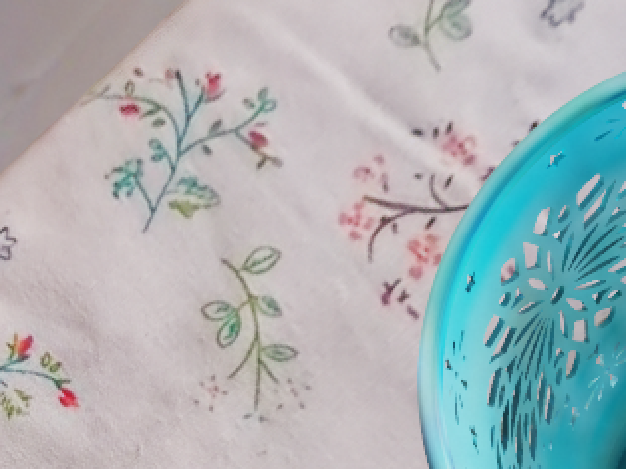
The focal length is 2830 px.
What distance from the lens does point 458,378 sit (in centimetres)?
55.7

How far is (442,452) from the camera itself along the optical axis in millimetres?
538

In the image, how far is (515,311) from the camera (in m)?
0.586

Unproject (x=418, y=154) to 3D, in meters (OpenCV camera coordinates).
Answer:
(0.027, -0.021, 0.721)

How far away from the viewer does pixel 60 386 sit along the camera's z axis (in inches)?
28.51

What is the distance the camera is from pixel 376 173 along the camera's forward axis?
0.722 metres

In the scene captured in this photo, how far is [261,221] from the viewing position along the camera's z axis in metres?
0.725

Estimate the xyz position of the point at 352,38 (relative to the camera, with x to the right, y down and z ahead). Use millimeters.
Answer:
(10, -51, 735)

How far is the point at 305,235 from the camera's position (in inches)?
28.40

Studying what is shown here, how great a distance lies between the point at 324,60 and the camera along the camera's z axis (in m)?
0.735

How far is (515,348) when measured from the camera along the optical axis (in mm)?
593
